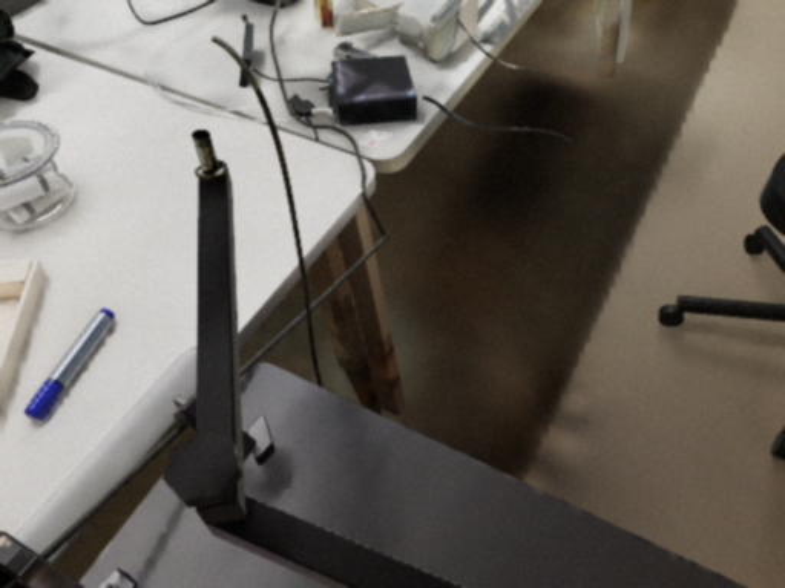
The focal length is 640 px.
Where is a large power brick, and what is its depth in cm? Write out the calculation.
Position in the image: (364, 101)
Edge pixels: (329, 86), (412, 81)
Apparent span = √((412 − 329)² + (86 − 81)²) = 83 px
Physical span ≈ 11.9 cm
Depth = focal length × physical span / apparent span = 640 × 11.9 / 83 = 91.8 cm
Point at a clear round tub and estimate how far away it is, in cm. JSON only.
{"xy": [32, 195], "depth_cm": 74.3}
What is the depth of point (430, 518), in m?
0.507
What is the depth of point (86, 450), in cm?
58.3
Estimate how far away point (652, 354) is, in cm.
149.7
